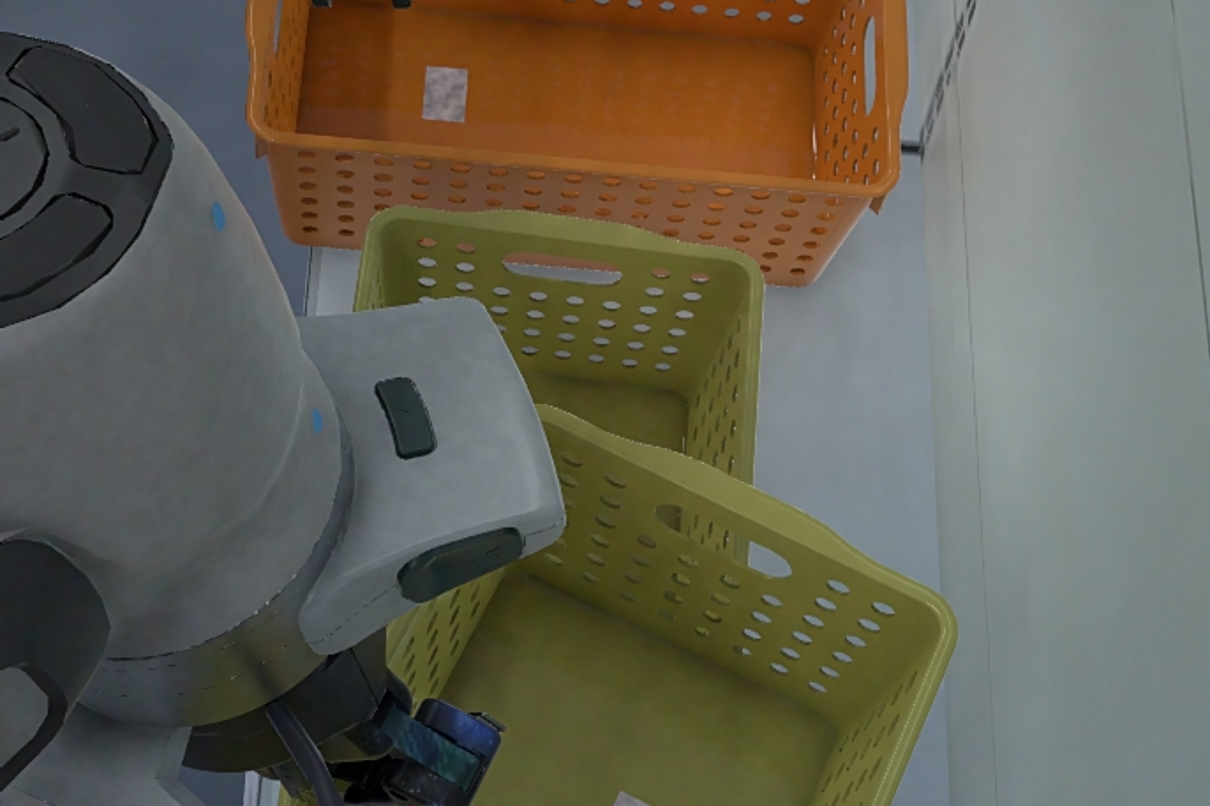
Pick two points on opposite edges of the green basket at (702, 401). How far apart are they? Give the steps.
Actual size ≈ 17.1 cm
Opposite edges: (366, 228), (759, 373)
Apparent size = √((759 − 366)² + (373 − 228)²) = 419 px
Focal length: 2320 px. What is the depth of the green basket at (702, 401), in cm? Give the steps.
Depth = focal length × actual size ÷ apparent size = 2320 × 17.1 ÷ 419 = 94.7 cm
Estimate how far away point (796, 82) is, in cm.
114.5
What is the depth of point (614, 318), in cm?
100.7
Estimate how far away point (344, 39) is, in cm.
111.9
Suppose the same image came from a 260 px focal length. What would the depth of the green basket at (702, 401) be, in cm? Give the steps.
Depth = focal length × actual size ÷ apparent size = 260 × 17.1 ÷ 419 = 10.6 cm
